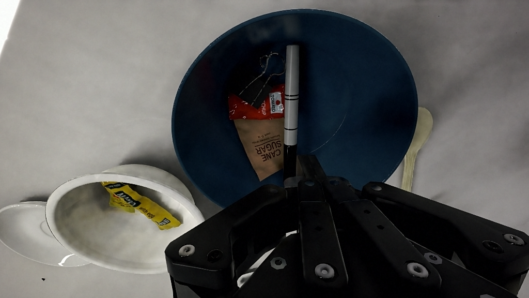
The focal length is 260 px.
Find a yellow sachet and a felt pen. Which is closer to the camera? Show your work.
Yellow sachet: at (138, 204), depth ≈ 27.8 cm
Felt pen: at (290, 130), depth ≈ 22.3 cm
Comparison: 22.3 < 27.8
Closer: felt pen
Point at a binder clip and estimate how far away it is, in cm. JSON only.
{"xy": [251, 87], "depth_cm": 21.8}
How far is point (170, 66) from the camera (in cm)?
21.7
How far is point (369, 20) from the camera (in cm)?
20.2
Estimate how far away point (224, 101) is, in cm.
23.3
